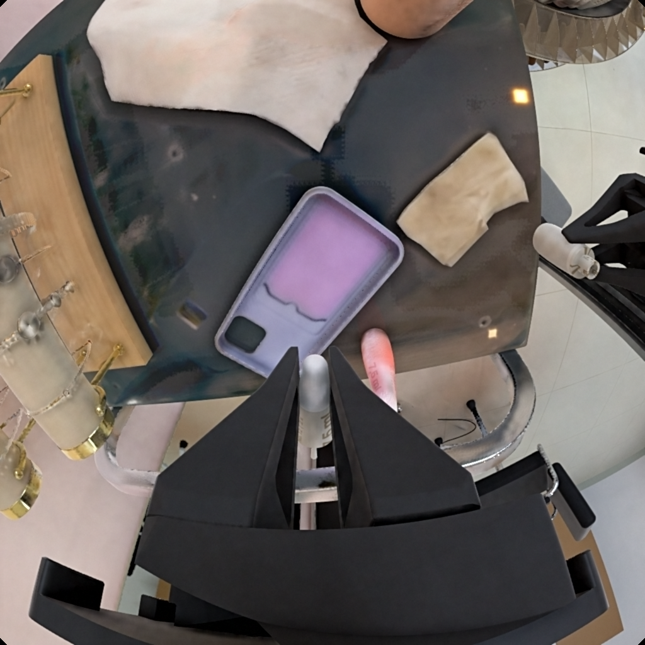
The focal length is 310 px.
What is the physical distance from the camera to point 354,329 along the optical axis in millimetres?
244

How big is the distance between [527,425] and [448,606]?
0.688 ft

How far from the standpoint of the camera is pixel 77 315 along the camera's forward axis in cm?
22.2

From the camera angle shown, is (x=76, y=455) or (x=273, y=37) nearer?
(x=273, y=37)

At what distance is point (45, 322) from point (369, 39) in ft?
0.866

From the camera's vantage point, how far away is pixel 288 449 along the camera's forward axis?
96mm

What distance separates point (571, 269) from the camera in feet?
0.435

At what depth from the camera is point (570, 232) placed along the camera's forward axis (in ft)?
0.437

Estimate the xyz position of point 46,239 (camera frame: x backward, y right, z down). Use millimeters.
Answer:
(-182, -232, -70)

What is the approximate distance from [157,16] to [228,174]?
0.118 meters

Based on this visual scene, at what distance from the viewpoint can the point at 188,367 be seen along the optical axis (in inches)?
10.61

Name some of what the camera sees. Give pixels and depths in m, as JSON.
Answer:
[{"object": "white bottle", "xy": [578, 266], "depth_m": 0.130}, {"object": "lilac phone case", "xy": [332, 237], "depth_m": 0.202}, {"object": "silver bracelet", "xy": [23, 324], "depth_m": 0.120}, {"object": "beige wipe", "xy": [432, 219], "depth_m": 0.188}, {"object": "coral polish bottle", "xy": [375, 353], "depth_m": 0.215}]

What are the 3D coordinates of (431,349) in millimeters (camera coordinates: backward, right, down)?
(-253, 92, 23)

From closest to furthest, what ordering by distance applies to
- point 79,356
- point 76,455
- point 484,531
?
1. point 484,531
2. point 76,455
3. point 79,356

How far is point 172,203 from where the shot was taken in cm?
19.0

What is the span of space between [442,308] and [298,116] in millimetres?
173

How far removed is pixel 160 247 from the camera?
208 mm

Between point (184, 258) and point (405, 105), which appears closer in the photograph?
point (405, 105)
